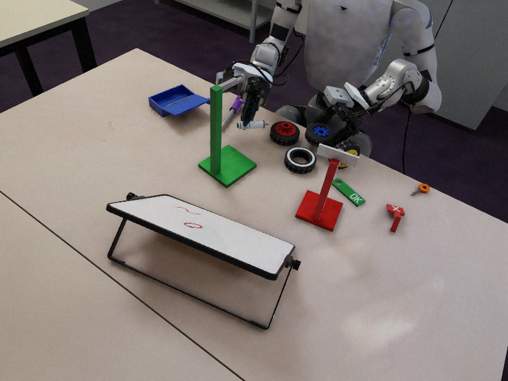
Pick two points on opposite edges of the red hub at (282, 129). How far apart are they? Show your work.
True size ~ 5.0 cm
Opposite edges: (275, 129), (295, 129)
Apparent size = 295 - 275 = 20 px
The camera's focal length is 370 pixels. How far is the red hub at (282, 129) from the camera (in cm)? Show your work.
Depth = focal length * true size / apparent size = 370 * 5.0 / 20 = 92.5 cm
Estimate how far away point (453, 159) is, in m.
2.160
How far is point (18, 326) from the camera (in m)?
0.569
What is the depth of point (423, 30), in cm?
82.0
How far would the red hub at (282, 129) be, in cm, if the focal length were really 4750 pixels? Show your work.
Depth = focal length * true size / apparent size = 4750 * 5.0 / 20 = 1187.5 cm
